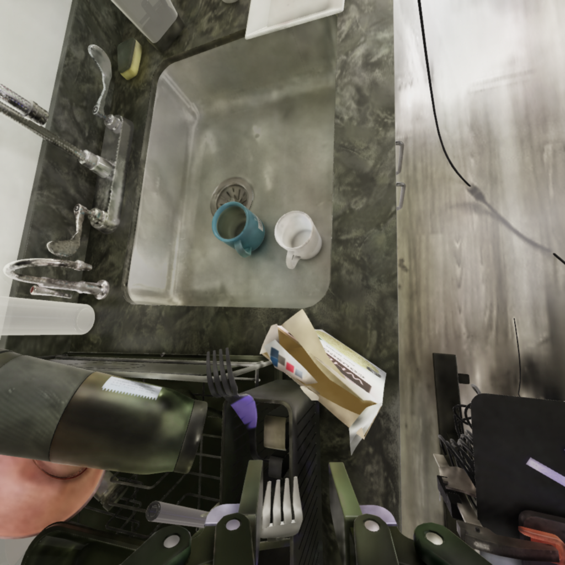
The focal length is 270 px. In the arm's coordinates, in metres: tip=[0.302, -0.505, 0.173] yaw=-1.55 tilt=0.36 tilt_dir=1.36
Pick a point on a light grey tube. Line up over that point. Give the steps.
Light grey tube: at (166, 510)
Going straight down, the gripper lands at: (349, 390)
Offset right in the picture ≈ -0.077 m
Offset up in the picture ≈ -0.026 m
Picture right, in the arm's axes = (cos(yaw), sin(yaw)) = (cos(-1.55), sin(-1.55)) = (0.021, -1.000)
Picture up, in the arm's axes = (-sin(yaw), cos(yaw)) = (1.000, 0.021)
Move = offset right * picture right + offset up * picture up = -0.077 * (0.021, -1.000) + (-0.026) * (1.000, 0.021) = (-0.028, 0.076) m
Goal = tip + move = (0.302, -0.505) + (-0.028, 0.076) = (0.274, -0.429) m
Length of the move = sqrt((-0.028)^2 + 0.076^2) = 0.081 m
Already lined up (within 0.02 m)? 0.081 >= 0.02, so no
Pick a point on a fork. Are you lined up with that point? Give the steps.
Fork: at (267, 532)
Going straight down, the gripper lands at: (349, 390)
Offset right in the picture ≈ -0.036 m
Offset up in the picture ≈ -0.059 m
Picture right, in the arm's axes = (cos(yaw), sin(yaw)) = (cos(-1.55), sin(-1.55)) = (0.021, -1.000)
Picture up, in the arm's axes = (-sin(yaw), cos(yaw)) = (1.000, 0.021)
Move = offset right * picture right + offset up * picture up = -0.036 * (0.021, -1.000) + (-0.059) * (1.000, 0.021) = (-0.060, 0.035) m
Goal = tip + move = (0.302, -0.505) + (-0.060, 0.035) = (0.242, -0.470) m
Length of the move = sqrt((-0.060)^2 + 0.035^2) = 0.069 m
Lined up (within 0.02 m)? 0.069 >= 0.02, so no
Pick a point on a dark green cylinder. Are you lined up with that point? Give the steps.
Dark green cylinder: at (90, 407)
Going straight down, the gripper lands at: (349, 390)
Offset right in the picture ≈ -0.183 m
Offset up in the picture ≈ 0.013 m, after correcting for the viewing angle (in raw pixels, the point is below the landing spot)
Picture right, in the arm's axes = (cos(yaw), sin(yaw)) = (cos(-1.55), sin(-1.55)) = (0.021, -1.000)
Picture up, in the arm's axes = (-sin(yaw), cos(yaw)) = (1.000, 0.021)
Move = offset right * picture right + offset up * picture up = -0.183 * (0.021, -1.000) + 0.013 * (1.000, 0.021) = (0.009, 0.183) m
Goal = tip + move = (0.302, -0.505) + (0.009, 0.183) = (0.311, -0.322) m
Length of the move = sqrt(0.009^2 + 0.183^2) = 0.183 m
Lined up (within 0.02 m)? 0.183 >= 0.02, so no
